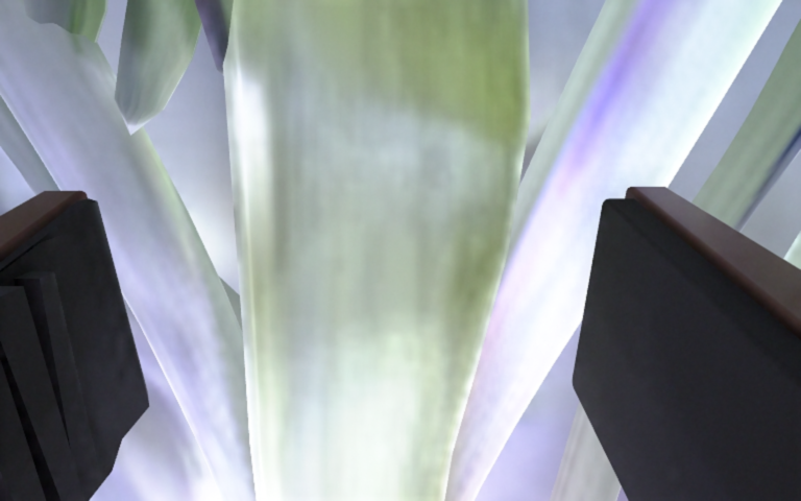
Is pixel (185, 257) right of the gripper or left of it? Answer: left
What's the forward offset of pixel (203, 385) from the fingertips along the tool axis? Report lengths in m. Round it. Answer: approximately 0.04 m
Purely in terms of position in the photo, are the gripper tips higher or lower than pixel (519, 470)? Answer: higher
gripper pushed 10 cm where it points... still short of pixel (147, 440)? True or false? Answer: false
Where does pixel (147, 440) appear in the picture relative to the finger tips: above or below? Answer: below
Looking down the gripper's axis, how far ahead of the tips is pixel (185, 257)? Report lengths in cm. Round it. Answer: approximately 4 cm
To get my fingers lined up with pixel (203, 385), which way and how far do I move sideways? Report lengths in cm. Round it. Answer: 3 cm left
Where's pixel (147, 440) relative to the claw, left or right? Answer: left
